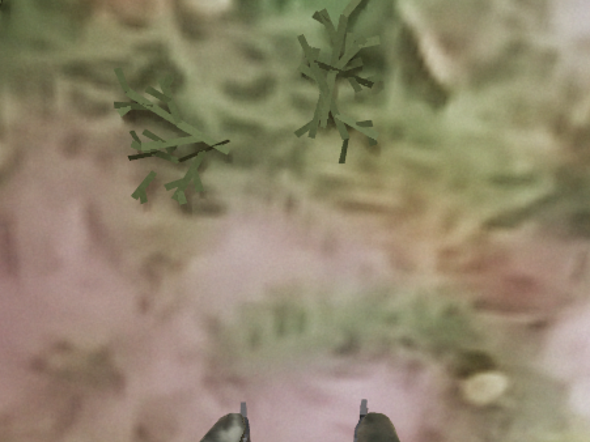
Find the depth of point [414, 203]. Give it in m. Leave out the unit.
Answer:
0.229
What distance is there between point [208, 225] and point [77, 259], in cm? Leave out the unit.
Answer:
4.0
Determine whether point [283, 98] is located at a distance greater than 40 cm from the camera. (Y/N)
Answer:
N
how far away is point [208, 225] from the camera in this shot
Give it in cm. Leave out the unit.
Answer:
23.5
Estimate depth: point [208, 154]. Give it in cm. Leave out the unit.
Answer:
22.5
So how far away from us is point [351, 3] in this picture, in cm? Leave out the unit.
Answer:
20.2
